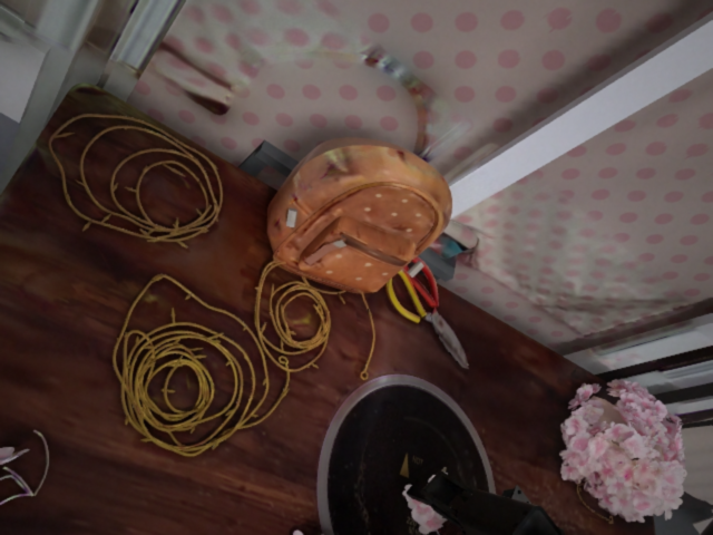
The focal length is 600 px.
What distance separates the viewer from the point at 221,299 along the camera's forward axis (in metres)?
0.725

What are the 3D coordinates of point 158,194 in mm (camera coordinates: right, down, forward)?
(-238, -88, 724)

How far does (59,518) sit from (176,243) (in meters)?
0.313

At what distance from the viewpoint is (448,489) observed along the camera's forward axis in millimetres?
658

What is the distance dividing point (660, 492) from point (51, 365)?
91.6 cm

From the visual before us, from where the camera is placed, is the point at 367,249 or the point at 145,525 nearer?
the point at 145,525

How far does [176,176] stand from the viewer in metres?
0.748

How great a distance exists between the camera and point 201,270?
2.370 ft

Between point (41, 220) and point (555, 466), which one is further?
point (555, 466)

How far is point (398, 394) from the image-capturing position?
842mm

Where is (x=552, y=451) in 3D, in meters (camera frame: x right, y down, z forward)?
(0.326, 0.308, 1.003)

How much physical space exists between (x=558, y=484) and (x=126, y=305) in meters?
0.738

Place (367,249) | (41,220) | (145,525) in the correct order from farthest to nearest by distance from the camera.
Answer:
(367,249) > (41,220) > (145,525)

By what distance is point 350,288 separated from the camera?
84.0 centimetres

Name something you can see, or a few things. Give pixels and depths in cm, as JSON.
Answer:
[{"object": "large yellow wire coil", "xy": [144, 410], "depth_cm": 61.1}, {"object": "orange backpack", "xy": [373, 206], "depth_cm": 72.5}]

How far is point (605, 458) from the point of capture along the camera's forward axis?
973 millimetres

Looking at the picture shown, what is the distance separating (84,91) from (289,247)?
0.304m

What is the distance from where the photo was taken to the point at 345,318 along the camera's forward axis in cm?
83.4
